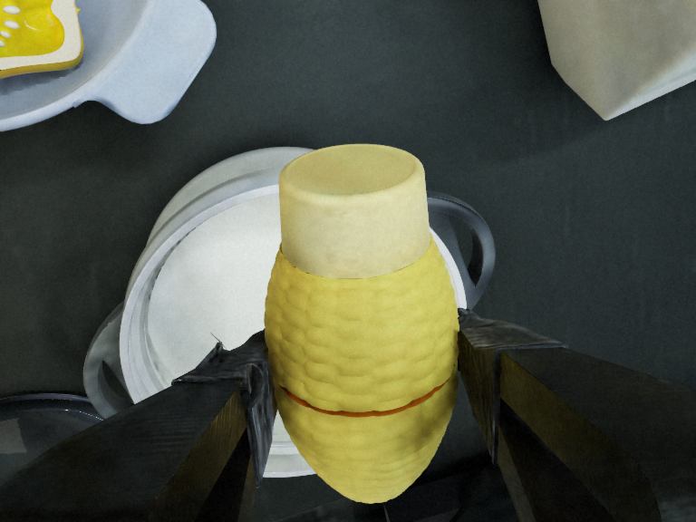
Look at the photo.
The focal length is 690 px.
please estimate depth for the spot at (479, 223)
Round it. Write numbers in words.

ten inches

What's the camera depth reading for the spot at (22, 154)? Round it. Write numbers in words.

ten inches

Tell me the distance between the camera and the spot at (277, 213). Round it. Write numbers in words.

eleven inches

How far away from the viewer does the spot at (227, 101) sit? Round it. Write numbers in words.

ten inches

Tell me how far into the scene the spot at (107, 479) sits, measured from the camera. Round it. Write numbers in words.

three inches

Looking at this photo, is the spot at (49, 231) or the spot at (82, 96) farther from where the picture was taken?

the spot at (49, 231)

